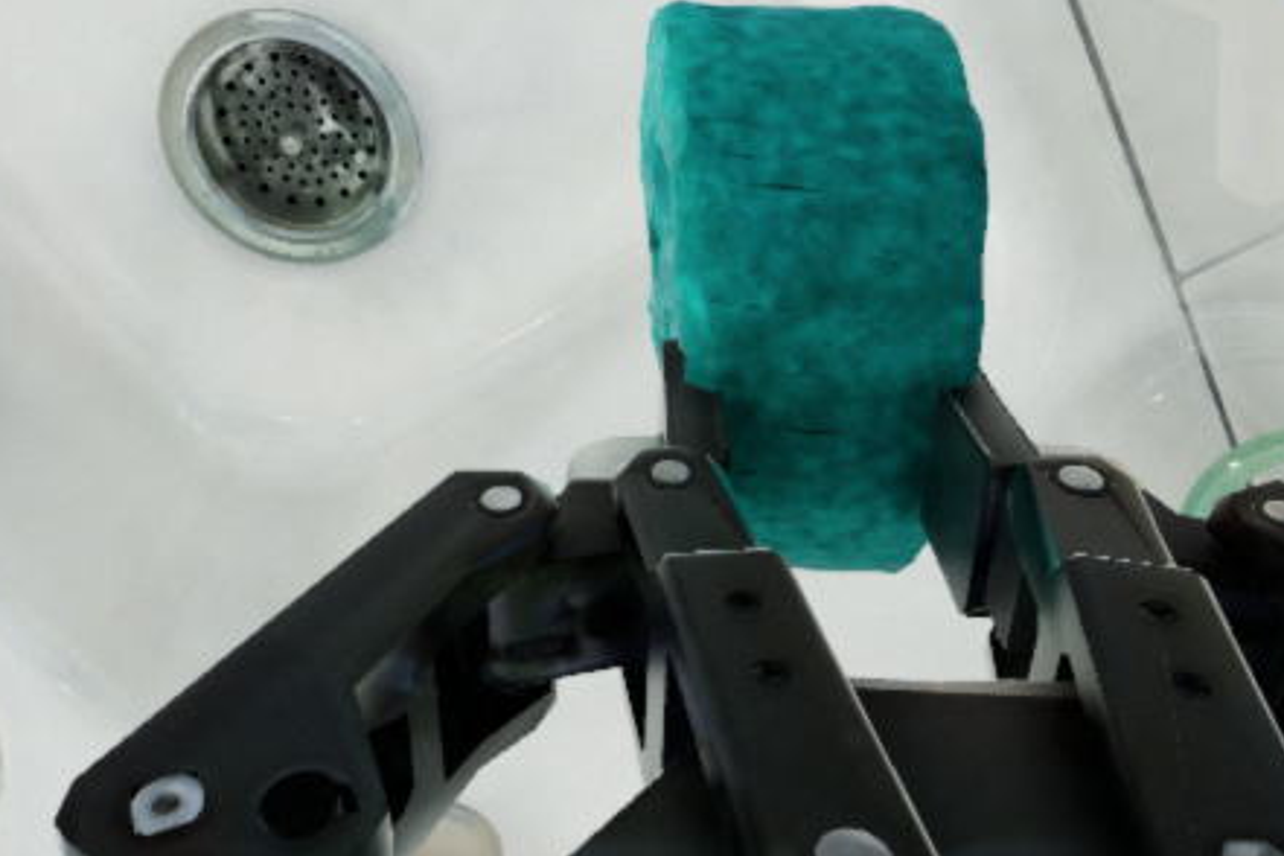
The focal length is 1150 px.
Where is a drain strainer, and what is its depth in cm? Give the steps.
Pixel: (272, 161)
Endpoints: (217, 61), (366, 210)
Size in the image = sqrt((366 - 217)^2 + (210 - 61)^2) = 211 px
Real size: about 8.9 cm
Depth = focal length * real size / size in the image = 1150 * 8.9 / 211 = 48.5 cm
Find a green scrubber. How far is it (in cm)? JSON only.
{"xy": [866, 278], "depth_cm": 14.8}
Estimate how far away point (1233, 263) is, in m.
0.32
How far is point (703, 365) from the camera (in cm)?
15.0
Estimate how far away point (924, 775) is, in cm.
8.8
